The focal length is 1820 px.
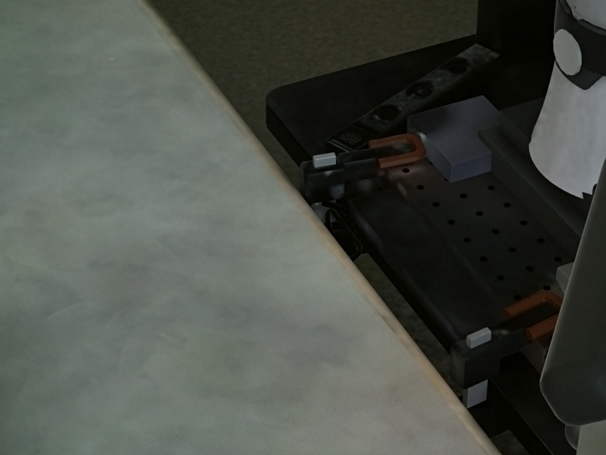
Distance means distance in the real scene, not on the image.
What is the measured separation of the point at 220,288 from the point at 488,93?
0.369 m

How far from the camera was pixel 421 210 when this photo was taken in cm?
142.7

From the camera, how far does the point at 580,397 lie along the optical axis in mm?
718

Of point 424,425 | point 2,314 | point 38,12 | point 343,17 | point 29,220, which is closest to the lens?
point 424,425

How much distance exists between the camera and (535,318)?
130.0 centimetres

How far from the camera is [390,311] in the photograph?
1.333 metres

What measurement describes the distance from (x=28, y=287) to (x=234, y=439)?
226mm

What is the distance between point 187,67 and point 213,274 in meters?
0.285

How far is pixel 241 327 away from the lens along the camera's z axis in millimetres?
1319

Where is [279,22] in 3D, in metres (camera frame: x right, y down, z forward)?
(-0.040, -0.346, 3.079)

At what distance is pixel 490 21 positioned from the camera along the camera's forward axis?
5.282 ft

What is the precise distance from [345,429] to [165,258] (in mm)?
228

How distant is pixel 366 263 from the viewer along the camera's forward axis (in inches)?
101.16

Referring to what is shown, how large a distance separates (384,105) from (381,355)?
322 mm

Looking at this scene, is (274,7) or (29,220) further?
(274,7)

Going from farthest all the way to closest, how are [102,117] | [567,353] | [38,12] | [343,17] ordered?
[343,17], [38,12], [102,117], [567,353]

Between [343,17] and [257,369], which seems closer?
[257,369]

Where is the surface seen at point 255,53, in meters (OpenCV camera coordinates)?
(-0.077, -0.287, 3.004)

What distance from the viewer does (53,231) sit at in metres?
1.409

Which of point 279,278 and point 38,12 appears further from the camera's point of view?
point 38,12

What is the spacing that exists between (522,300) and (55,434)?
1.136 feet

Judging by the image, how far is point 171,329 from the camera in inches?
51.90

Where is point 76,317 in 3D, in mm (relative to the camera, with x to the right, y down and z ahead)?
(-165, 65, 1329)
